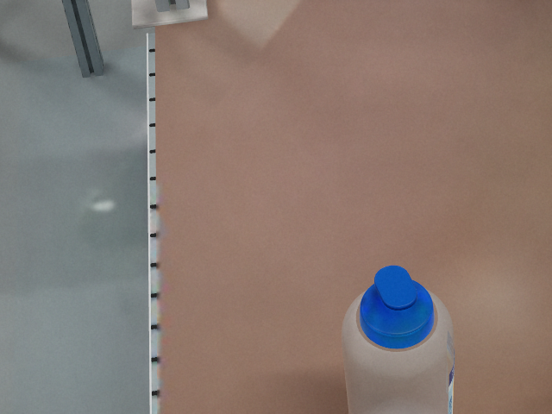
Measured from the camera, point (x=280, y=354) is 1.50 m away.
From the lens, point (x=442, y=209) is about 1.59 m away.
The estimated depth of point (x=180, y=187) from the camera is 1.64 m.
